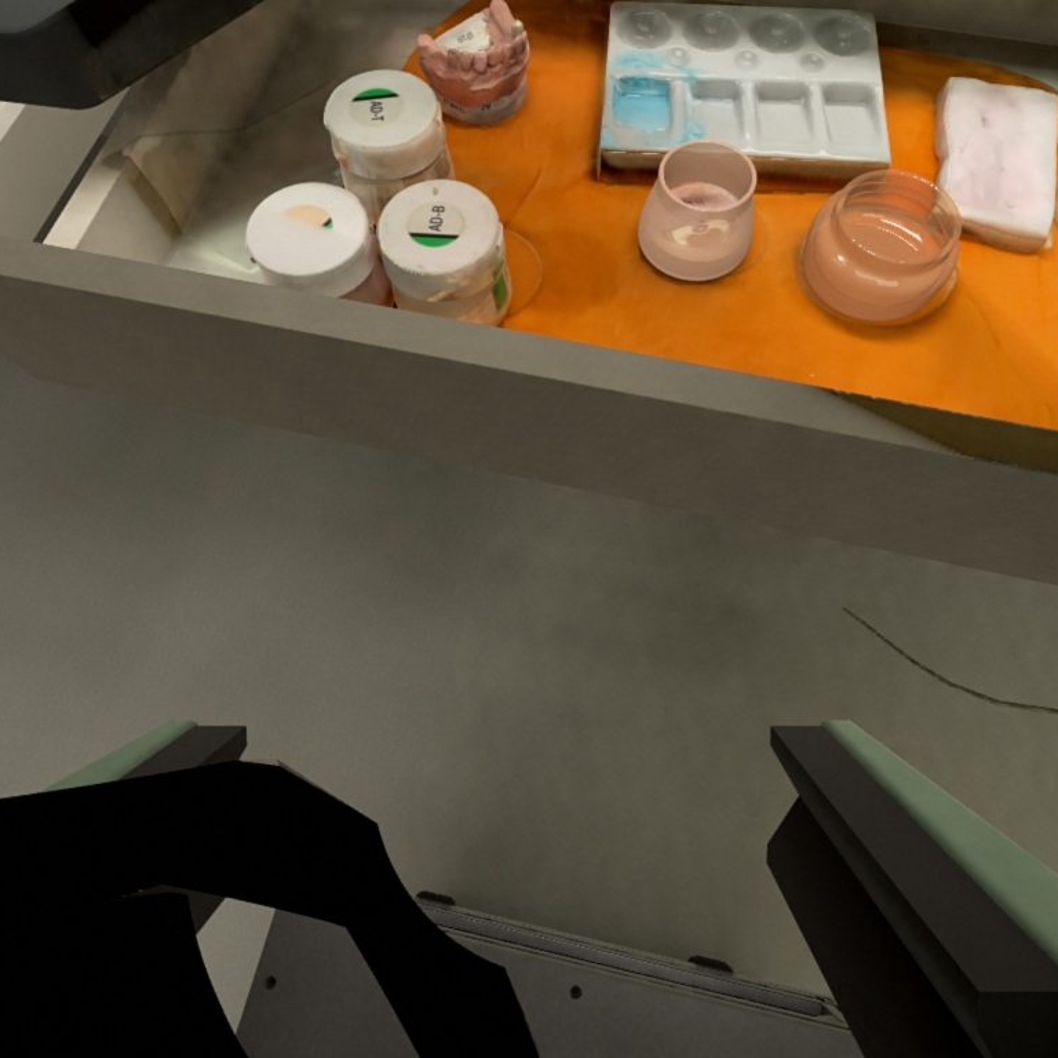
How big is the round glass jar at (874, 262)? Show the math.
Physical size ≈ 7.7 cm
Opposite edges: (848, 315), (918, 175)
Apparent size = √((918 − 848)² + (315 − 175)²) = 157 px
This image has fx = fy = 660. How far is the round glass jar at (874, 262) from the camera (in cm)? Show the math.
Depth = focal length × physical size ÷ apparent size = 660 × 7.7 ÷ 157 = 32.4 cm
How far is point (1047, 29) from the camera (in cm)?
44.5
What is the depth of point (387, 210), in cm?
31.7
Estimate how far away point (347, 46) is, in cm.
44.0
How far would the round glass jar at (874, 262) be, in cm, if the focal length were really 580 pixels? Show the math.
Depth = focal length × physical size ÷ apparent size = 580 × 7.7 ÷ 157 = 28.4 cm
